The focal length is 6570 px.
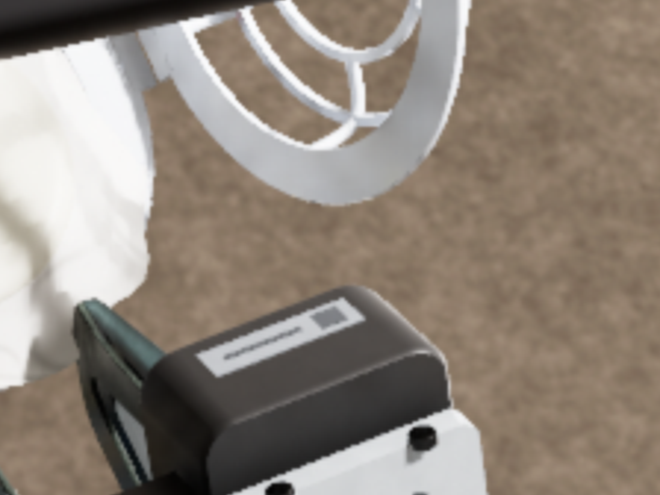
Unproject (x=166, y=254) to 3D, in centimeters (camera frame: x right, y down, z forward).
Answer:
(-7.5, 0.3, 300.2)

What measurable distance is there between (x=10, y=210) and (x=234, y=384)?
0.129m

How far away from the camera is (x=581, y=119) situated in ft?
10.041

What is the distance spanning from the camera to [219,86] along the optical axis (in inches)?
43.66

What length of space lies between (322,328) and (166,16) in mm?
164

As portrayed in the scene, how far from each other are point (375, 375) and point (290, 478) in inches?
0.79

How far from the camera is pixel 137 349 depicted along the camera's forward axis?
108.1cm

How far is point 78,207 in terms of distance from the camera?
3.622 feet

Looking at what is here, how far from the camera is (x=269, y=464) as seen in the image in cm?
97.7

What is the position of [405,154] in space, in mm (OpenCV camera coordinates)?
(12, -15, 1074)

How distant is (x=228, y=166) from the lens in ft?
9.938

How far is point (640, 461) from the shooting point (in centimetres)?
297.2

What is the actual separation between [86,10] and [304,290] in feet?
7.143

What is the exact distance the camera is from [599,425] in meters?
2.979

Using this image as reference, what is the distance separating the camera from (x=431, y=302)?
9.854 ft

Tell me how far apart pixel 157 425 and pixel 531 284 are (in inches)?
80.03

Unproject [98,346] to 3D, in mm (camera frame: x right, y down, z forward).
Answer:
(-38, 16, 1085)
